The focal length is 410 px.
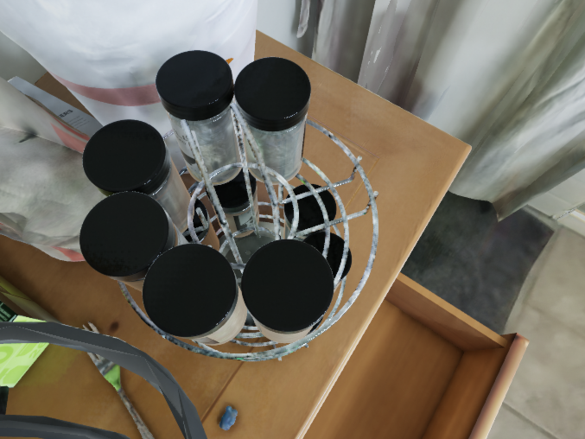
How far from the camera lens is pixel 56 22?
22.3 cm

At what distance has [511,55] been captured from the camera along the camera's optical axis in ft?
2.937

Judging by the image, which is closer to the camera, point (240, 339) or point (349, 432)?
point (240, 339)

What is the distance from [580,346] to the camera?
129.8cm

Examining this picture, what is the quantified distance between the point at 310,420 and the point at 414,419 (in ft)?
0.990

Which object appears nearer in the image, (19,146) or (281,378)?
(19,146)

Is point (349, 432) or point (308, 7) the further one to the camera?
point (308, 7)

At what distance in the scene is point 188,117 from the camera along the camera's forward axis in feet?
0.768

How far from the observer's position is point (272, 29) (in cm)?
106.5

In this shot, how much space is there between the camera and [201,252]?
0.201 metres

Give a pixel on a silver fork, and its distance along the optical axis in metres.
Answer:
(104, 367), 0.398 metres

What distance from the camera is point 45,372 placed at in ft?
1.300

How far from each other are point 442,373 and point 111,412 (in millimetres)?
483

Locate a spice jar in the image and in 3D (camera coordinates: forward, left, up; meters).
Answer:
(293,289), at (0.197, 0.000, -0.033)

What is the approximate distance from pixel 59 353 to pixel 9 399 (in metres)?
0.057

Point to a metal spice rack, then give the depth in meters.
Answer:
[249,246], 0.436 meters

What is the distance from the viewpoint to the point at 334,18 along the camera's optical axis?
1.040 meters

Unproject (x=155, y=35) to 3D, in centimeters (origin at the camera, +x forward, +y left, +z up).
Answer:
(24.9, 8.5, 11.4)

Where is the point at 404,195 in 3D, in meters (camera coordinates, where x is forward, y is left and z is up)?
(0.474, -0.128, 0.027)

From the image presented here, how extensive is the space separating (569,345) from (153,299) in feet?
4.838
